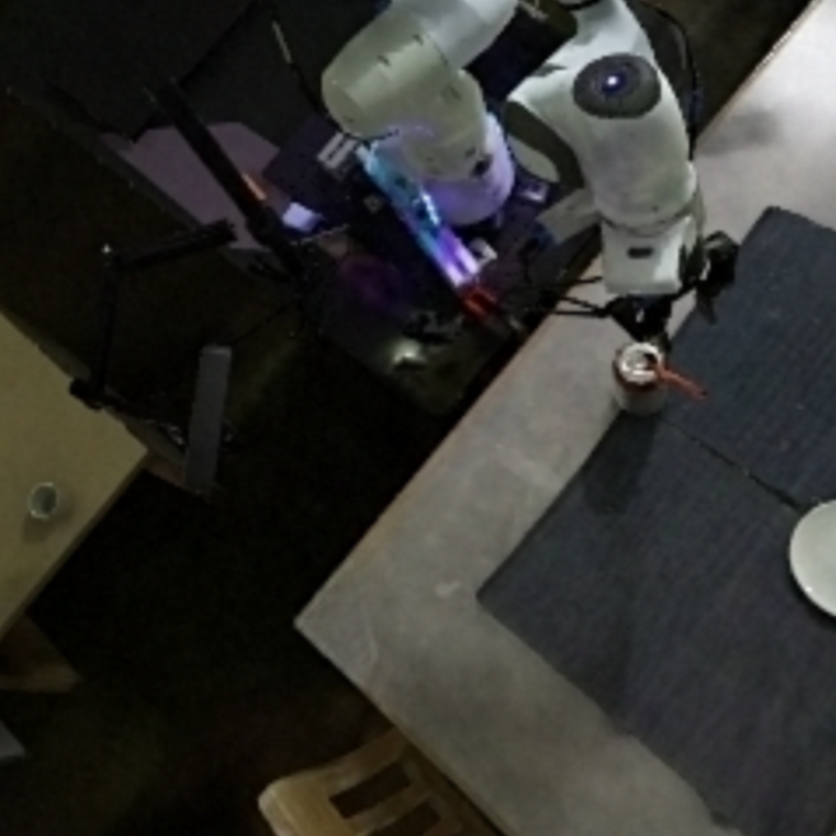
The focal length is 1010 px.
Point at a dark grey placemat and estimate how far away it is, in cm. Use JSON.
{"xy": [592, 589], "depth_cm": 124.5}
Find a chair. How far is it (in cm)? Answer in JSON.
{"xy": [302, 813], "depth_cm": 115.6}
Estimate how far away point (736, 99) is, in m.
1.422
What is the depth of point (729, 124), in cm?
141.2
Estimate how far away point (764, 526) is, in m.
1.211
